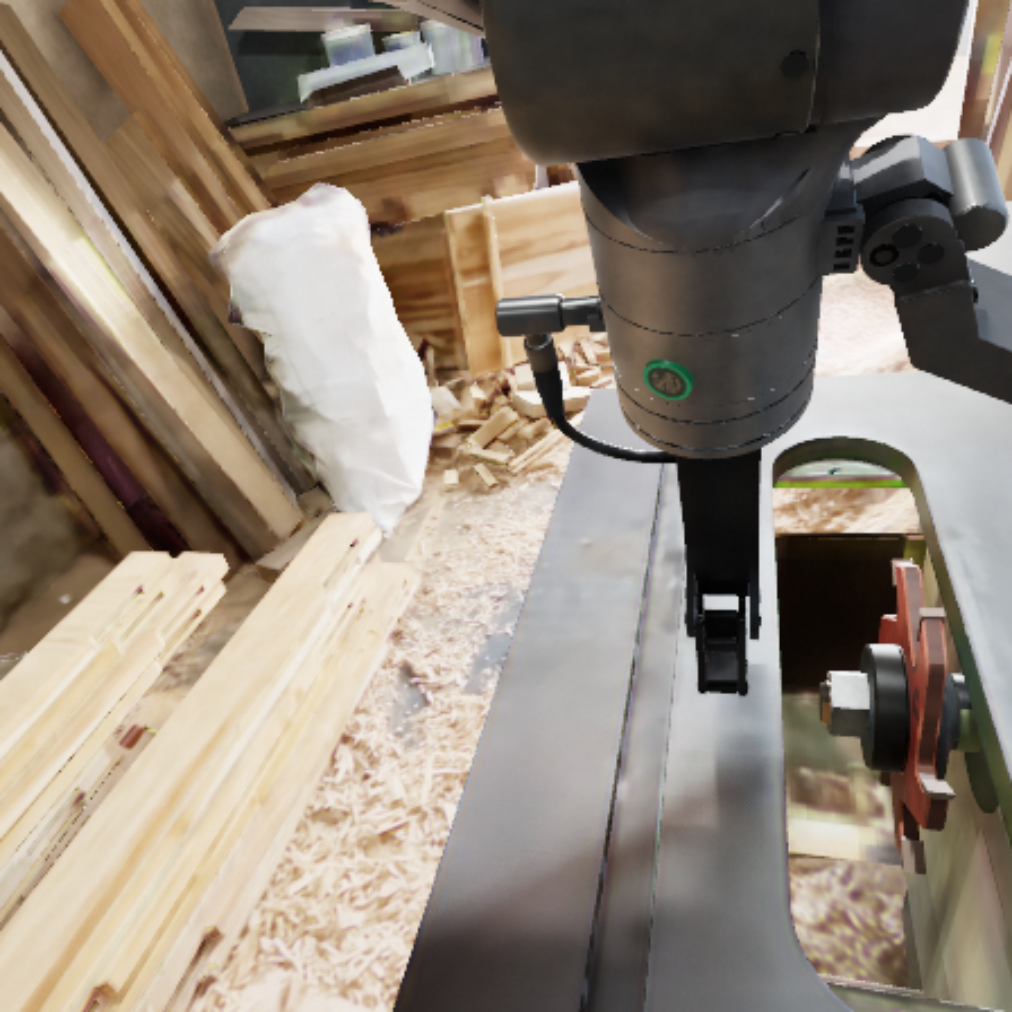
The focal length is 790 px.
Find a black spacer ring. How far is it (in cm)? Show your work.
Pixel: (886, 746)
Endpoints: (882, 643), (886, 772)
Apparent span = sqrt((886 - 882)^2 + (772 - 643)^2) = 129 px
Actual span ≈ 6.6 cm
Distance = focal length * actual span / apparent span = 790 * 6.6 / 129 = 40.4 cm
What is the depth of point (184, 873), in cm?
126.8
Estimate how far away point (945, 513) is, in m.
0.472
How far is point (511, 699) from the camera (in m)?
0.417
